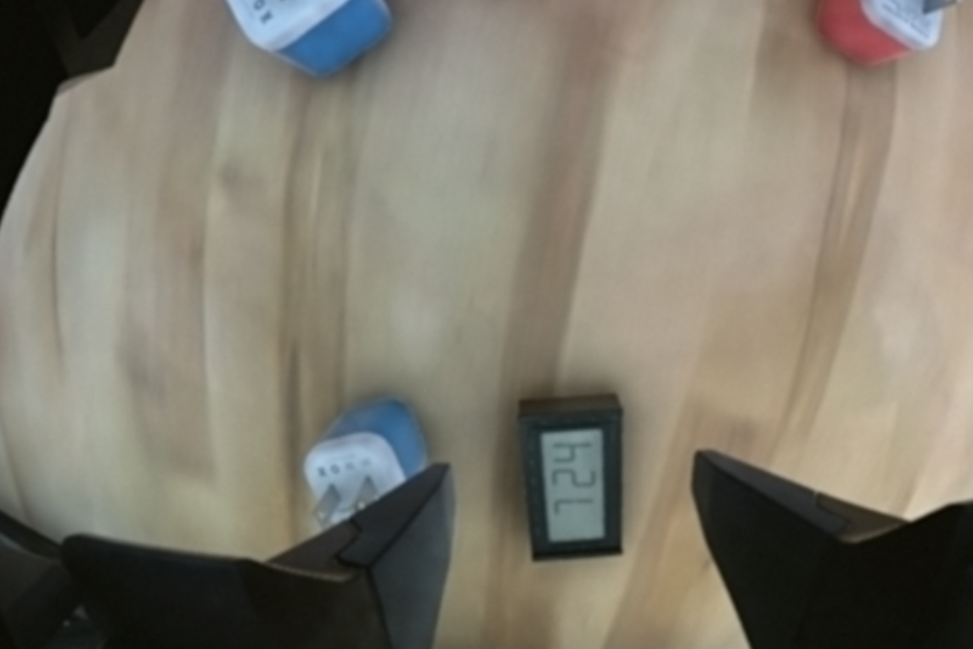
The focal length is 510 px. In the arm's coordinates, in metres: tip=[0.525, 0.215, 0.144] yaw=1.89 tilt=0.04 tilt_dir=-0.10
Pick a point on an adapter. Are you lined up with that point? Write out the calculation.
Adapter: pixel (331, 5)
Spot straight below the gripper: (559, 390)
Offset right in the picture ≈ -0.055 m
Offset up in the picture ≈ 0.116 m
Picture right, in the arm's axes = (cos(yaw), sin(yaw)) = (cos(1.89), sin(1.89)) = (-0.314, 0.949)
Picture up, in the arm's axes = (-sin(yaw), cos(yaw)) = (-0.949, -0.314)
Move = offset right × picture right + offset up × picture up = -0.055 × (-0.314, 0.949) + 0.116 × (-0.949, -0.314) = (-0.093, -0.089) m
Target = tip + move = (0.525, 0.215) + (-0.093, -0.089) = (0.432, 0.126) m
Distance to move = √((-0.093)² + (-0.089)²) = 0.129 m
Lined up (within 0.02 m)? 0.129 ≥ 0.02, so no
